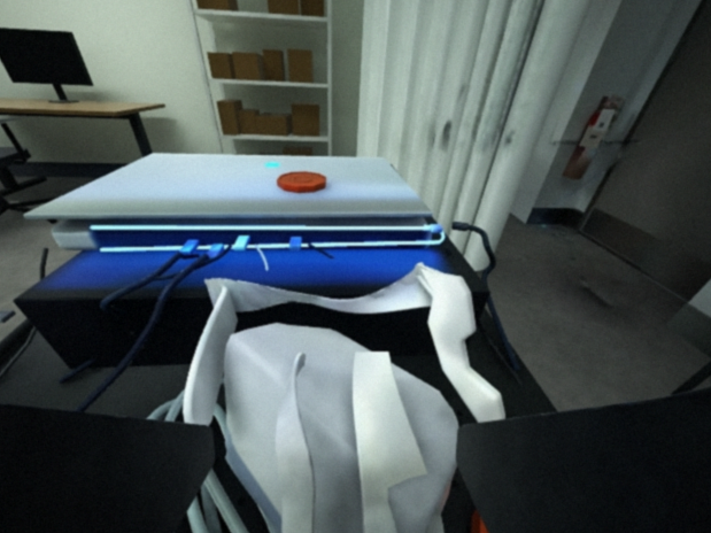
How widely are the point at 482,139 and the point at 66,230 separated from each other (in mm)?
1493

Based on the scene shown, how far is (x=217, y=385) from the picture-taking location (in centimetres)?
19.2

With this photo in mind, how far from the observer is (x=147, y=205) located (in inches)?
11.11

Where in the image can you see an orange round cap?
(288, 184)

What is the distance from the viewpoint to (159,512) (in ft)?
0.190

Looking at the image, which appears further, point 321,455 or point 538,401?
point 538,401

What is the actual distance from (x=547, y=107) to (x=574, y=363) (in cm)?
113.7

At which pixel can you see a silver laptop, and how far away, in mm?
(202, 215), 272 mm

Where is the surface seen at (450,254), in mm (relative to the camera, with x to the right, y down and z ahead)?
(109, -14, 321)

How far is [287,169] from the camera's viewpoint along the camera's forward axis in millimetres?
416

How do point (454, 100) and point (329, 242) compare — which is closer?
point (329, 242)

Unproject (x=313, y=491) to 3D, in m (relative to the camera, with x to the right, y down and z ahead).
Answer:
(-0.017, 0.090, 0.110)

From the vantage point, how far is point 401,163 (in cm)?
148.4

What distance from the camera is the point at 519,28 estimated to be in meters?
1.099

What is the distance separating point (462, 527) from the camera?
0.186m

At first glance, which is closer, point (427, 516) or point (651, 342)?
point (427, 516)

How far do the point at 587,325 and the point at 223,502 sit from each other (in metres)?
1.801

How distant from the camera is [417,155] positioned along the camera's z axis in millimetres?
1464

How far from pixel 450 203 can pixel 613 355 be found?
1040 mm
